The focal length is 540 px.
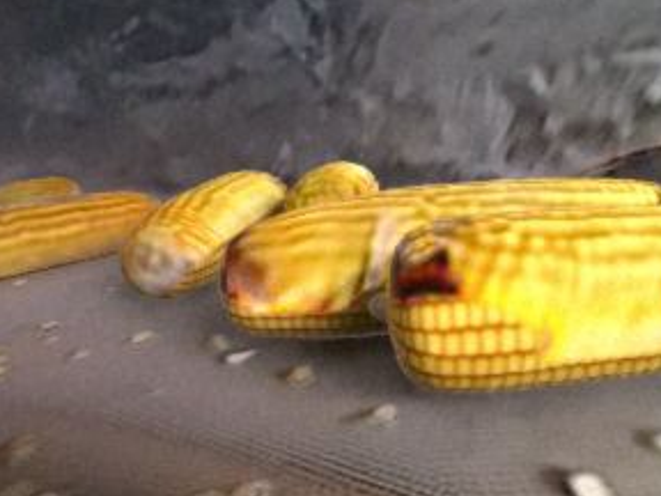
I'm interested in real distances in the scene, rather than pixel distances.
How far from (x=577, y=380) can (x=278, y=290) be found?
4.14 inches

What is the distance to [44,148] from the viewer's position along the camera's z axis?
92.2 centimetres

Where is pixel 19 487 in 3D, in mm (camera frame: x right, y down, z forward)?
(-80, 64, 163)

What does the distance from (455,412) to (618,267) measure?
2.44 inches

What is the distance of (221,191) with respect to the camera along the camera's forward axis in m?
0.37

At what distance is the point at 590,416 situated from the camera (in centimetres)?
13.7

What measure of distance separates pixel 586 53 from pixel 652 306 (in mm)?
289

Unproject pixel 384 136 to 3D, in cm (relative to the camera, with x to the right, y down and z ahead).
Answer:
(5.2, -10.1, 49.5)

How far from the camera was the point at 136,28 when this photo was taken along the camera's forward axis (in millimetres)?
679

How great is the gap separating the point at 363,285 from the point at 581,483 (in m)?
0.10

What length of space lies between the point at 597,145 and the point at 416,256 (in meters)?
0.30

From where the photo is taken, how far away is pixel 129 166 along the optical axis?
31.26 inches

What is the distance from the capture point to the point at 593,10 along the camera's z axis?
0.34m

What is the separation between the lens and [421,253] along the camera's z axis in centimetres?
14.2

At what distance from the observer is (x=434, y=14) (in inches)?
16.51

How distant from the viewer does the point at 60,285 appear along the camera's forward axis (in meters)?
0.41

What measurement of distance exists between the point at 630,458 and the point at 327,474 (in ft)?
0.24

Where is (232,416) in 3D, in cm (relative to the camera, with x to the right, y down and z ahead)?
(-2.9, 5.3, 18.1)
